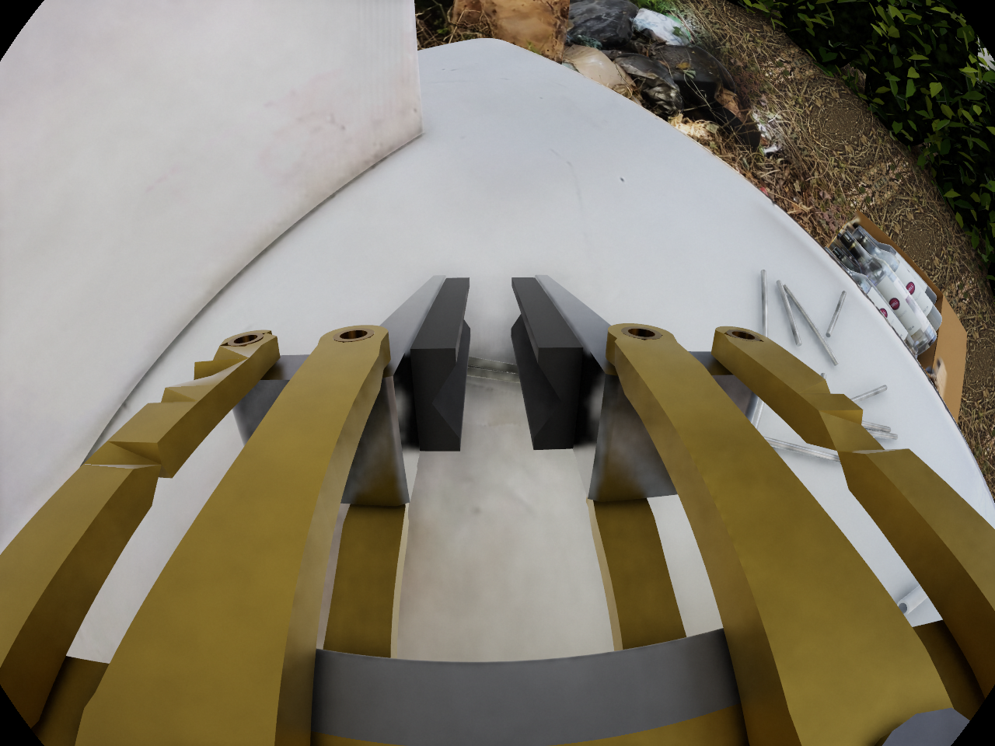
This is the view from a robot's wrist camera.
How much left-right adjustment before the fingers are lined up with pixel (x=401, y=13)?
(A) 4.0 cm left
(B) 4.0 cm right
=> (A) 4.0 cm left
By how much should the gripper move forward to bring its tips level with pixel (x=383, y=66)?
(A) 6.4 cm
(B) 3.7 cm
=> (A) 6.4 cm
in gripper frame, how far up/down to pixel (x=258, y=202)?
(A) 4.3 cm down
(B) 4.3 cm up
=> (B) 4.3 cm up
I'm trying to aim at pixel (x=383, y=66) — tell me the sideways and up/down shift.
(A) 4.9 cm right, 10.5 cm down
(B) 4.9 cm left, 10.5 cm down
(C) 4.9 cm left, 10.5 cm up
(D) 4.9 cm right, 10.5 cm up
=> (C) 4.9 cm left, 10.5 cm up
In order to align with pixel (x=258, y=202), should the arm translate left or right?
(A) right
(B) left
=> (B) left
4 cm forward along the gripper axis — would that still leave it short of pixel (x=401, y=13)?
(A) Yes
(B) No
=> (A) Yes
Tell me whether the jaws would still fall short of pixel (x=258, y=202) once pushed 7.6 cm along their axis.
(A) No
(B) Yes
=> (A) No
